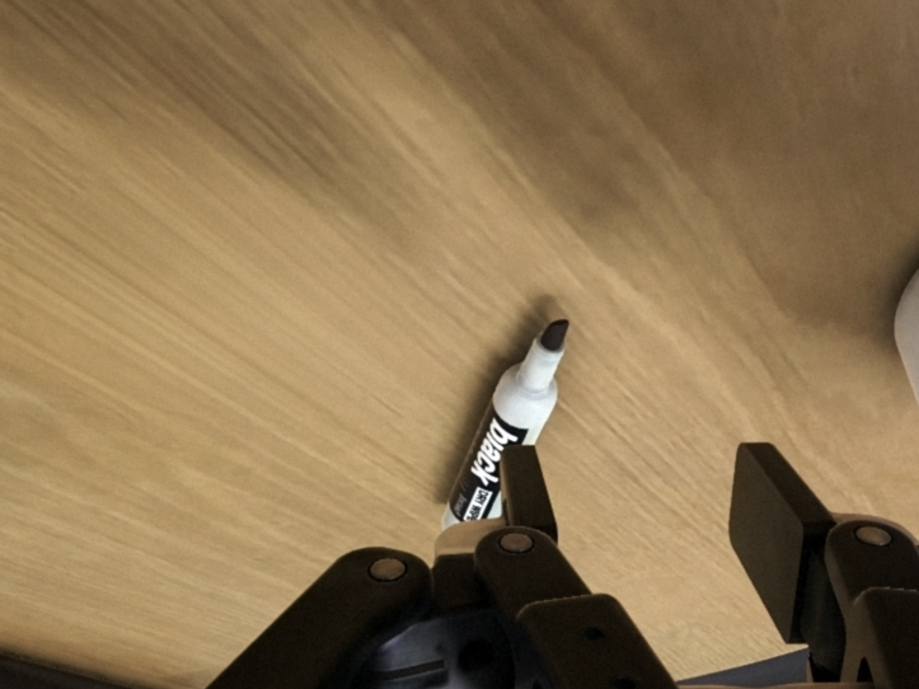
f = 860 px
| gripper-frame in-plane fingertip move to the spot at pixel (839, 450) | 0.095m right, 0.043m down |
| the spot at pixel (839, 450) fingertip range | 0.157m |
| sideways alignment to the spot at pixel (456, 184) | 0.035m left |
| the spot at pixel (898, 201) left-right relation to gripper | right |
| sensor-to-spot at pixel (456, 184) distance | 0.190m |
